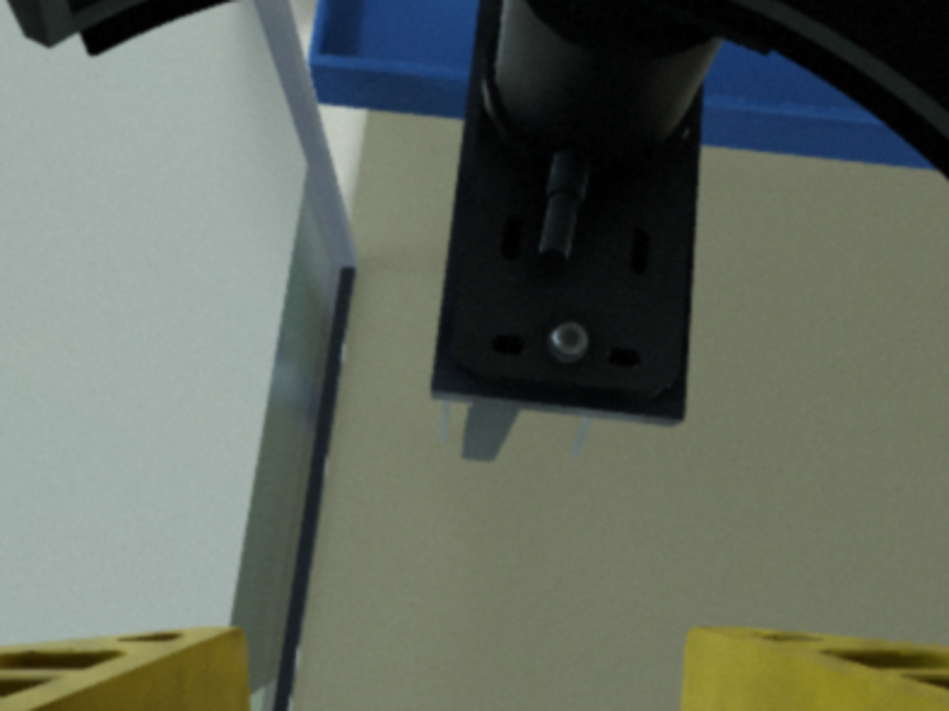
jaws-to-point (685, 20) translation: right 5.6 cm / up 10.3 cm / forward 11.6 cm
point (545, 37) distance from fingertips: 16.6 cm
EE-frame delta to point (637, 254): right 6.1 cm / up 4.6 cm / forward 17.4 cm
